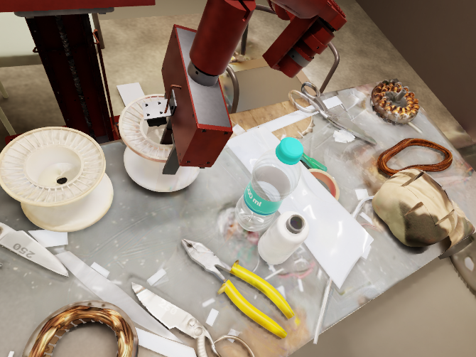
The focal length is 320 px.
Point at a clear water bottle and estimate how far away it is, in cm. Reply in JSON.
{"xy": [268, 188], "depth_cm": 45.9}
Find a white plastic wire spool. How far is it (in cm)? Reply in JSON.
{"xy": [55, 150], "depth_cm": 48.6}
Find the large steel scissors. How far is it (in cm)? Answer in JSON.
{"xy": [13, 242], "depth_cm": 47.7}
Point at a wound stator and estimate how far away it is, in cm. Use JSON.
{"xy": [43, 347], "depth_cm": 39.2}
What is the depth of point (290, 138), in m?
0.430
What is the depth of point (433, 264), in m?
1.992
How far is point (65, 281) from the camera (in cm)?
48.4
